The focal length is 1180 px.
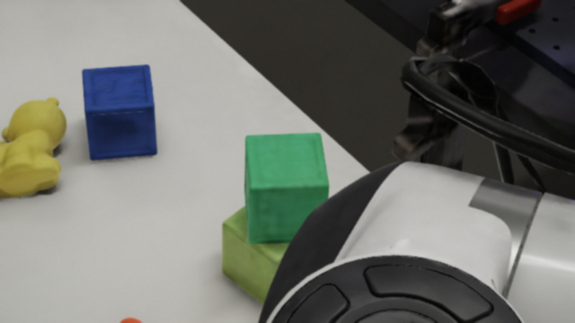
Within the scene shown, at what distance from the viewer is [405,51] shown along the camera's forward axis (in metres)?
2.079

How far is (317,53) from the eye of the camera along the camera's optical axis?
6.781ft

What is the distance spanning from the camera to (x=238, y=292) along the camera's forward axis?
2.825 ft

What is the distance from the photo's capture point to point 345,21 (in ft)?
7.017

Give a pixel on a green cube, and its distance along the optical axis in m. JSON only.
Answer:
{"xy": [297, 190], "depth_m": 0.792}

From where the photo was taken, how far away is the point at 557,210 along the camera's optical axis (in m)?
0.368

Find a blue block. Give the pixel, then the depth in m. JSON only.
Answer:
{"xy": [123, 94], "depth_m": 0.937}

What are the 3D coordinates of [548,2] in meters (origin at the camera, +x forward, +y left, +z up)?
(0.931, -0.205, 0.125)

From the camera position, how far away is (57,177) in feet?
3.014

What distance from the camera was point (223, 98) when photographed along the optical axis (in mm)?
1021

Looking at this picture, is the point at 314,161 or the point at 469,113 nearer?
the point at 469,113

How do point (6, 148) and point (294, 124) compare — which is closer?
point (6, 148)

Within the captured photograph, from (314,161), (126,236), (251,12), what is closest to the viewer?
(314,161)

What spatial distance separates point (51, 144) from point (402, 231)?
638 mm

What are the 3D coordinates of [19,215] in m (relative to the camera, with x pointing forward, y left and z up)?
(0.911, 0.206, -0.042)

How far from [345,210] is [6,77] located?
0.714 m

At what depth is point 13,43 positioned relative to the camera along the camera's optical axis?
106.8 cm

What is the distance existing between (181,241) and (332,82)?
1142 mm

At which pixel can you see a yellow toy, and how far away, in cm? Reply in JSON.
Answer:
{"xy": [30, 146], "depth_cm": 92.3}

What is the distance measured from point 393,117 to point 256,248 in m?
1.152
